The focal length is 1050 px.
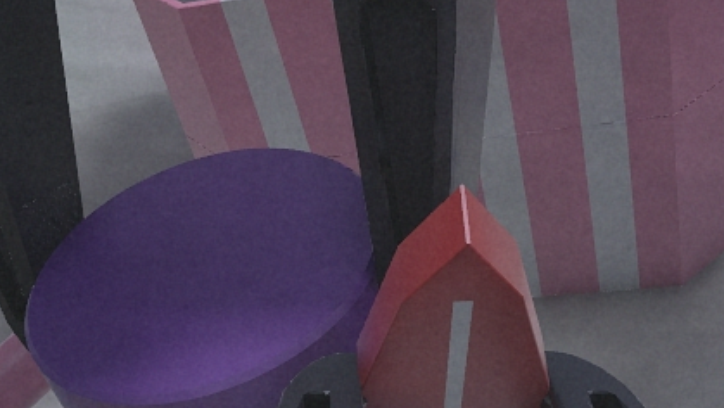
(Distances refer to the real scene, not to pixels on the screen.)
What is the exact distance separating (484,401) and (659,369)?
271 mm

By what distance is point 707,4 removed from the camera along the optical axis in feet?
1.07

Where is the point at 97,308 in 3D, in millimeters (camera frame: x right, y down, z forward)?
(-34, 13, 132)

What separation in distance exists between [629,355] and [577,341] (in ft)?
0.06

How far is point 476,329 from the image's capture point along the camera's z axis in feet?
0.29

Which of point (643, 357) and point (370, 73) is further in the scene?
point (643, 357)

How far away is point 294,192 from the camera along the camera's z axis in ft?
0.47

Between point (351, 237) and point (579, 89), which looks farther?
point (579, 89)

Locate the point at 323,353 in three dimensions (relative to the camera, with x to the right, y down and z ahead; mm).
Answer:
(-4, 17, 121)

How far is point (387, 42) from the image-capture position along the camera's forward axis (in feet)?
0.38

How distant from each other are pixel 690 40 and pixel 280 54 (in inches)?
5.02

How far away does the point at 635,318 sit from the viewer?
1.227 feet

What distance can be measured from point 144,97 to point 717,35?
0.34 m

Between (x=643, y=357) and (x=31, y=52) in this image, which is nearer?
(x=31, y=52)

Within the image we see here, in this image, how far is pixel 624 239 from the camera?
0.37 m

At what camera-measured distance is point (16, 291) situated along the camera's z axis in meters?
0.15

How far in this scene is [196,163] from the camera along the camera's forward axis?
15.4 cm
